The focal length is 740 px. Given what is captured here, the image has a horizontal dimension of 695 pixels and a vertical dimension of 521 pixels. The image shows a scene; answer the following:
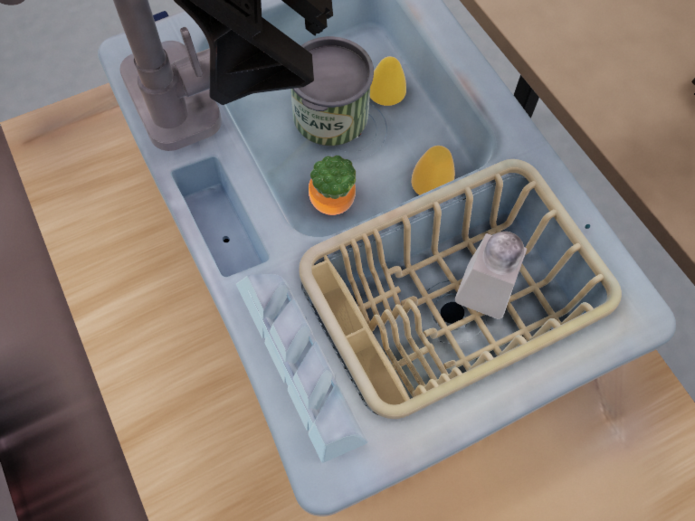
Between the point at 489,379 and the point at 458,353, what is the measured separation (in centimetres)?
5.7

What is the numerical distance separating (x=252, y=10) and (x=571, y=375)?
0.291 m

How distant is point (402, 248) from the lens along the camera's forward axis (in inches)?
21.34

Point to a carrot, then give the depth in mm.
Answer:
(331,173), 547 mm

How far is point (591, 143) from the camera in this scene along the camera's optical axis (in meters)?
0.704

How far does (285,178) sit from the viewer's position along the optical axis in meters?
0.591

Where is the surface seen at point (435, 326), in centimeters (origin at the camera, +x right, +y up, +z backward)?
(6.4, -4.8, -54.1)

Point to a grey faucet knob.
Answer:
(199, 63)

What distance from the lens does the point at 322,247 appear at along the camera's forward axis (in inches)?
19.49

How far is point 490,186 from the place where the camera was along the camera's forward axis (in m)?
0.530

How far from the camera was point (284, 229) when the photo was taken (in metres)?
0.511

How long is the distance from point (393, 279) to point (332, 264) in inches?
2.48

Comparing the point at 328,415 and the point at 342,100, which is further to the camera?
the point at 342,100

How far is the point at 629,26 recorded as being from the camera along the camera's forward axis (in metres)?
0.761

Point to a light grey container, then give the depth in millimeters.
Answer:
[509, 253], 470 millimeters

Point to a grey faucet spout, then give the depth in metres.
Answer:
(132,14), 0.434 metres

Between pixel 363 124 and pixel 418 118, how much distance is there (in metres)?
0.049

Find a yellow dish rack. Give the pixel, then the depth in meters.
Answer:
(341,326), 0.518 meters

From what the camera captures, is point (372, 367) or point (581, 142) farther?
point (581, 142)

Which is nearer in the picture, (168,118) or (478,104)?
(168,118)

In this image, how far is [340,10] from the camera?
63.0 cm

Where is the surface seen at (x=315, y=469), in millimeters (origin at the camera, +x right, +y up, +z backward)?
(-19, -125, -443)
